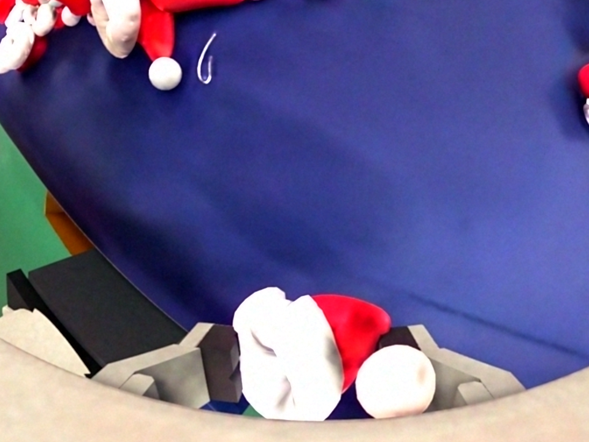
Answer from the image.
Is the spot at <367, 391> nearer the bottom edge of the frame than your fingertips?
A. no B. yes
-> B
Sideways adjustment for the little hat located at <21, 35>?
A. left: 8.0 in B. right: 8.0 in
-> A
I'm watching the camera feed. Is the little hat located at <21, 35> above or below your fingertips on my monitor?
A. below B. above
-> B
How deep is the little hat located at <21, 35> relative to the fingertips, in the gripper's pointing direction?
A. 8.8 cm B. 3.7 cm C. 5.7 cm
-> B
